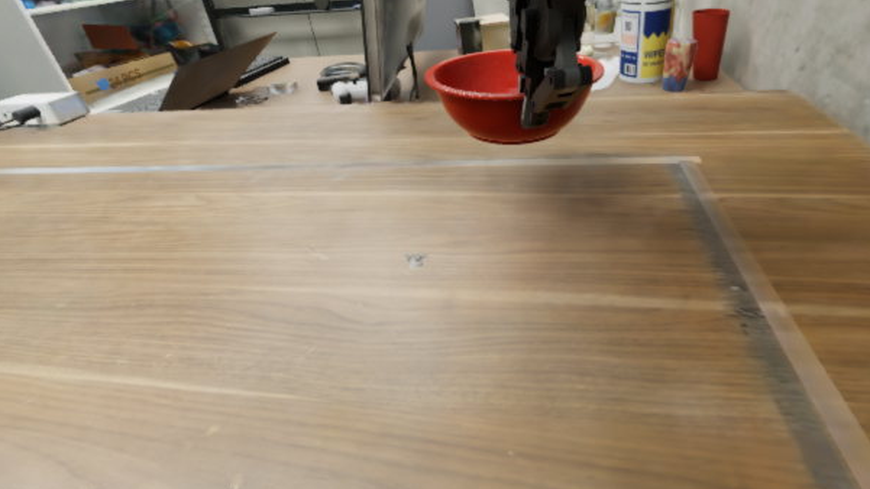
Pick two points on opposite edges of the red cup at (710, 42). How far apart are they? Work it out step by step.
Real size ≈ 14.5 cm
Opposite edges: (710, 8), (710, 80)
Apparent size = 80 - 8 = 72 px
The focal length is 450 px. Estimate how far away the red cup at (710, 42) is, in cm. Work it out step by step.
Depth = focal length × real size / apparent size = 450 × 14.5 / 72 = 90.6 cm
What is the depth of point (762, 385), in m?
0.280
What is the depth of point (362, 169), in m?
0.593
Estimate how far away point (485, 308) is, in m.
0.357
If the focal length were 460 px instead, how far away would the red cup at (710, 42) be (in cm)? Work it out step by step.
Depth = focal length × real size / apparent size = 460 × 14.5 / 72 = 92.6 cm
